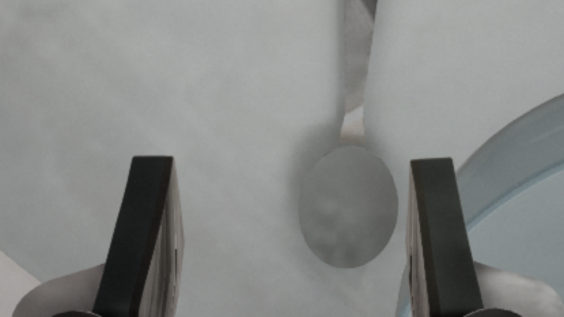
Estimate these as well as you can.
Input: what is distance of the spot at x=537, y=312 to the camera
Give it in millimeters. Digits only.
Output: 128
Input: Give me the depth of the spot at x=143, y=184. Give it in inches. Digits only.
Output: 5.9
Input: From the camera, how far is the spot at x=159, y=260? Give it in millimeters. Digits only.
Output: 143
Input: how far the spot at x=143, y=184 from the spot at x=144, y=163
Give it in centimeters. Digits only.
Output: 0.5
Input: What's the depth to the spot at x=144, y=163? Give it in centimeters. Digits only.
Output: 15.4
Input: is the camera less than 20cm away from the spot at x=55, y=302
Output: yes
